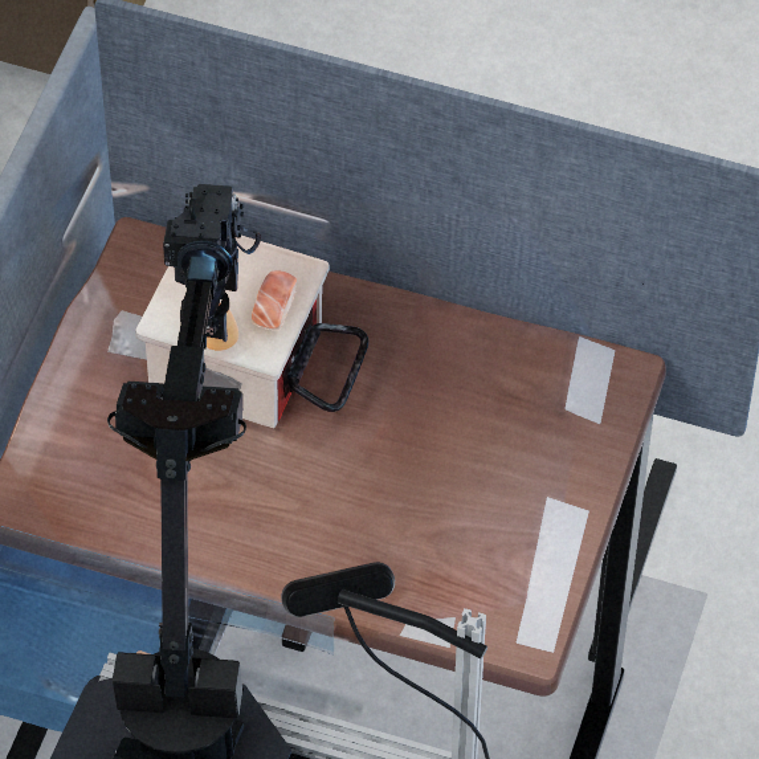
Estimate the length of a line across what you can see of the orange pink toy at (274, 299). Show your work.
True size ≈ 6.0 cm
Edges: (265, 328), (283, 271)
Apparent size = sqrt((283 - 265)^2 + (328 - 271)^2) = 60 px
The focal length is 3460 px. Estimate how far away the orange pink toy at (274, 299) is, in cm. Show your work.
Distance from the camera = focal length * true size / apparent size = 3460 * 6.0 / 60 = 346.0 cm
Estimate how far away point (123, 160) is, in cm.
342.0
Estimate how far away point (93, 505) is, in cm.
327.8
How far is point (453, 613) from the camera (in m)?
3.23
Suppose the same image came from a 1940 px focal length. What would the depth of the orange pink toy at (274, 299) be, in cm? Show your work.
Distance from the camera = focal length * true size / apparent size = 1940 * 6.0 / 60 = 194.0 cm
